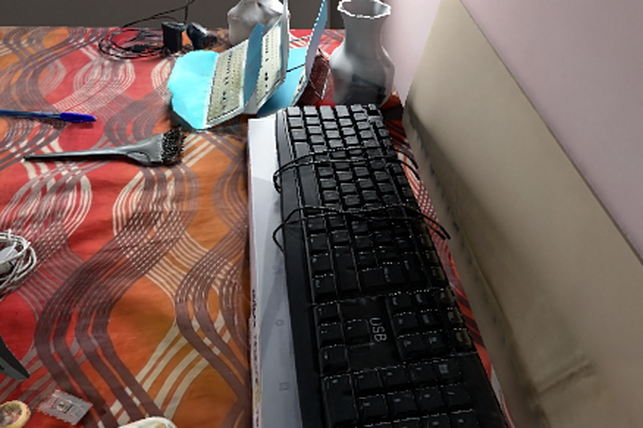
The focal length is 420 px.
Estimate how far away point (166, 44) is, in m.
0.713
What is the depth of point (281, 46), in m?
0.628
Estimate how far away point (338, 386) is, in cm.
29.1
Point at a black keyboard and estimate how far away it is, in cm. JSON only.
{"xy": [392, 292], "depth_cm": 35.7}
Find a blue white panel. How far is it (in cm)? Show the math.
Pixel: (204, 90)
Endpoints: (171, 101), (262, 63)
Span in the image = √((262 - 171)² + (101 - 63)²) = 99 px
True span ≈ 13.9 cm
Depth = focal length × true span / span in the image = 420 × 13.9 / 99 = 59.0 cm
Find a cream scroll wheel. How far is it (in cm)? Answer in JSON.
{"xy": [13, 421], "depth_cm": 30.1}
